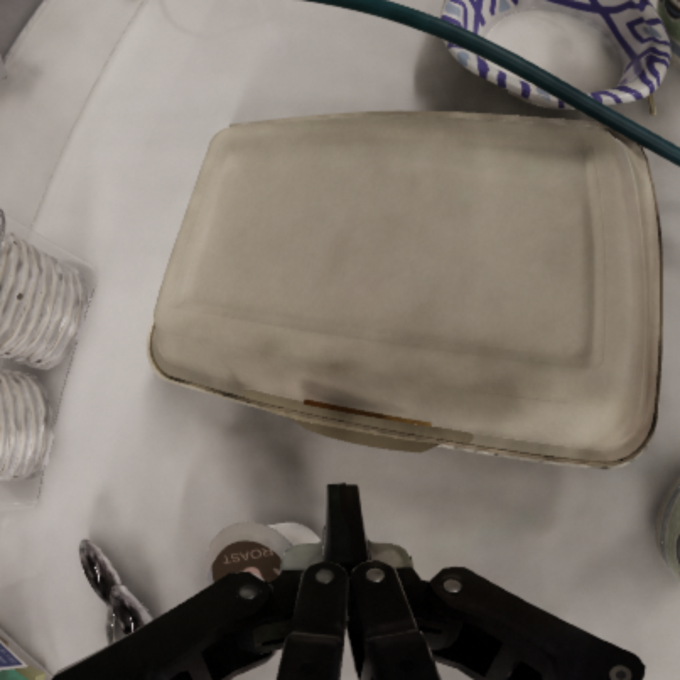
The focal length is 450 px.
* **pre-approach gripper alignment for the beige takeout container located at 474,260:** Right by 4.8 cm and up by 7.8 cm.
* **point 464,203 separation from fingertips:** 11.7 cm.
* **TCP to the beige takeout container along tool axis:** 2.9 cm.
* **left or right from the fingertips to point 574,329:** Right.
* **tool-frame up/down offset to point 574,329:** Up by 6.0 cm.
